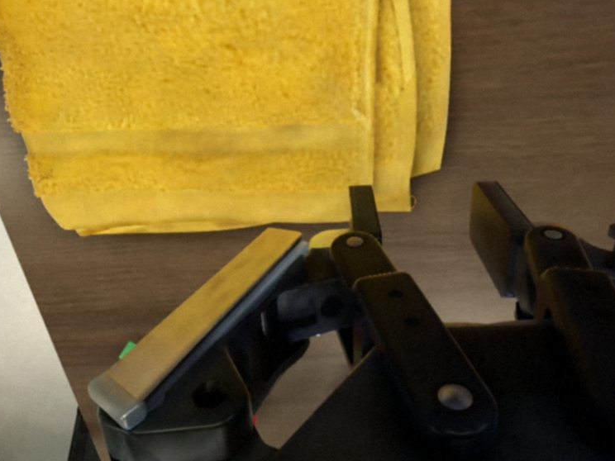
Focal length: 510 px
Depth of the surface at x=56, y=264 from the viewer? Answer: 27.9cm
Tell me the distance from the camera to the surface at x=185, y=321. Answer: 9.4cm
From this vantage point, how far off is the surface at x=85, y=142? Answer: 21.8cm
